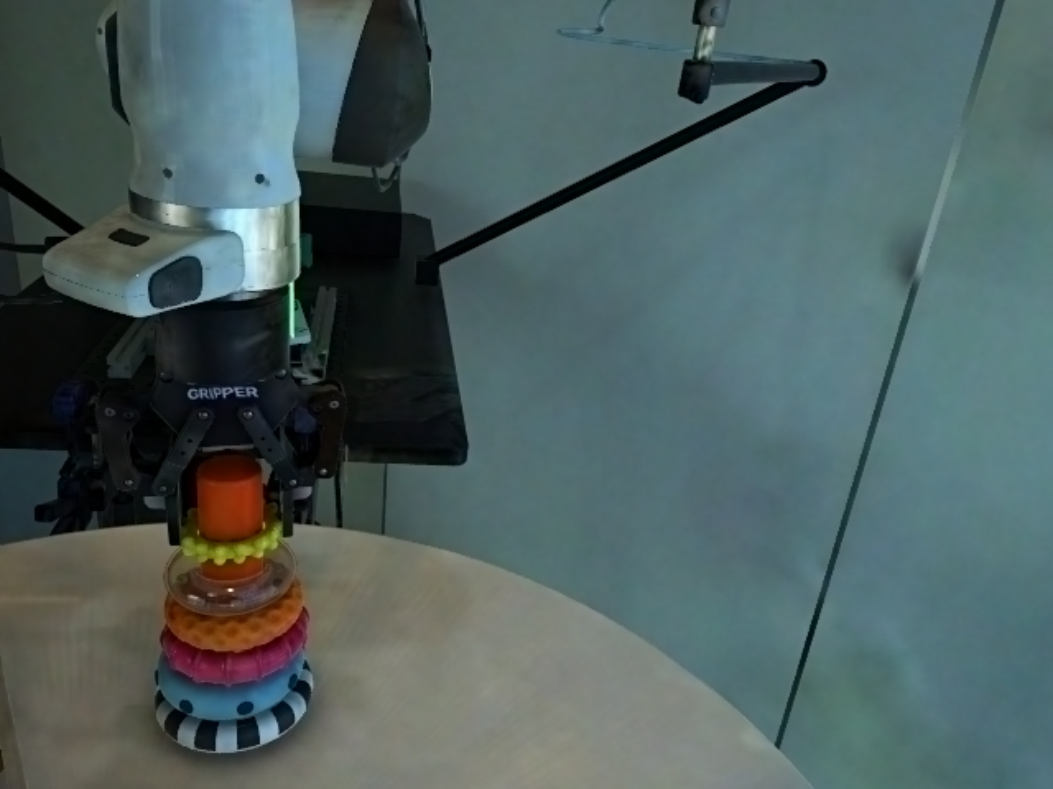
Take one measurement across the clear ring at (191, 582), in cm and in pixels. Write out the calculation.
Real size ~ 8.0 cm
Edge pixels: (164, 583), (295, 575)
Size in pixels = sqrt((295 - 164)**2 + (583 - 575)**2) = 131 px
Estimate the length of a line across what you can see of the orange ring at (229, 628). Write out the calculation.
Real size ~ 8.3 cm
Edge pixels: (169, 626), (302, 609)
Size in pixels = sqrt((302 - 169)**2 + (626 - 609)**2) = 134 px
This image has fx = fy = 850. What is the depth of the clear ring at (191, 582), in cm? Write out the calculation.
Depth = focal length * real size / size in pixels = 850 * 8.0 / 131 = 51.9 cm
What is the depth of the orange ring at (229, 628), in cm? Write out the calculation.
Depth = focal length * real size / size in pixels = 850 * 8.3 / 134 = 52.6 cm
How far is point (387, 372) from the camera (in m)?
1.15
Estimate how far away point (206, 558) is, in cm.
53.0
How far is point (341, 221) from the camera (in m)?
1.62
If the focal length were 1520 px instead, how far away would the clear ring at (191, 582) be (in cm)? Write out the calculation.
Depth = focal length * real size / size in pixels = 1520 * 8.0 / 131 = 92.8 cm
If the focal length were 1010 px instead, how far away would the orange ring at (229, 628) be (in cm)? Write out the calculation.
Depth = focal length * real size / size in pixels = 1010 * 8.3 / 134 = 62.6 cm
